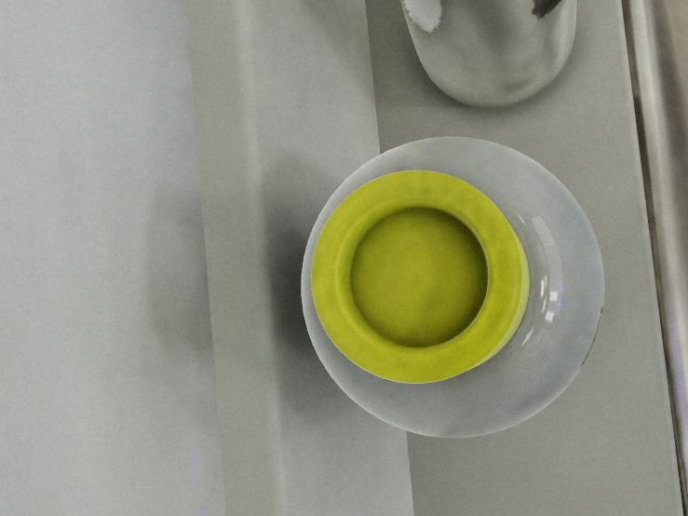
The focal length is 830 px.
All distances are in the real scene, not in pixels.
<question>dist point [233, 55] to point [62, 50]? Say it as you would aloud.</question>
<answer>fifty-three millimetres</answer>
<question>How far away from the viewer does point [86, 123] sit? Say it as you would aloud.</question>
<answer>one hundred thirty-five millimetres</answer>
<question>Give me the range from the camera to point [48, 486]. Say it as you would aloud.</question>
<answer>one hundred fifteen millimetres</answer>
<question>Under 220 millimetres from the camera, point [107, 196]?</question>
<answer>yes</answer>
